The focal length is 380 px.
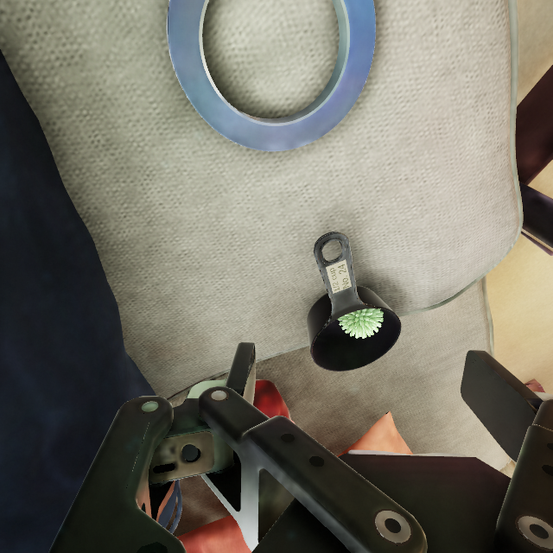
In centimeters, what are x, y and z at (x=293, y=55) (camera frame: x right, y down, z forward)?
(0.9, -12.3, 21.0)

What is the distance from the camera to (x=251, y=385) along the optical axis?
0.426 ft

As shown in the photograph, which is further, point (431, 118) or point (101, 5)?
point (431, 118)

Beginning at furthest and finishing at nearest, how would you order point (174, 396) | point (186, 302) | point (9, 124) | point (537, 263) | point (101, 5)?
1. point (537, 263)
2. point (174, 396)
3. point (186, 302)
4. point (101, 5)
5. point (9, 124)

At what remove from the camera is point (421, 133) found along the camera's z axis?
0.243 m

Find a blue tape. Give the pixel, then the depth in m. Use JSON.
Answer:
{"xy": [204, 91], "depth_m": 0.198}

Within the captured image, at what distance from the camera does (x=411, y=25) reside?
0.211 meters

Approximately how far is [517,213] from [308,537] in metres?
0.331

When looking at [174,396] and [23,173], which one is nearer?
[23,173]

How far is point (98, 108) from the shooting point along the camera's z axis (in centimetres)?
21.1

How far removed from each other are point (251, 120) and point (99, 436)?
21.1 centimetres

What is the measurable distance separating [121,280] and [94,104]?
12.8 centimetres

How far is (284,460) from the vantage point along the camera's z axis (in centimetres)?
7.9

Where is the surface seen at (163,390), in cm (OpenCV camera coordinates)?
(-12.1, 12.1, 40.1)

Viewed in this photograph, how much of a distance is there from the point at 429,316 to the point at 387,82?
11.69 inches

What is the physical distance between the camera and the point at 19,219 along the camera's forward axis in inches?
6.51

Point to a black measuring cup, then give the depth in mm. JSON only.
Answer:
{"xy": [353, 356], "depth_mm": 367}

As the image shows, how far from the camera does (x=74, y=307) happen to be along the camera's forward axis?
0.199 m

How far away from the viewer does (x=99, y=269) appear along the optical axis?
0.762 feet
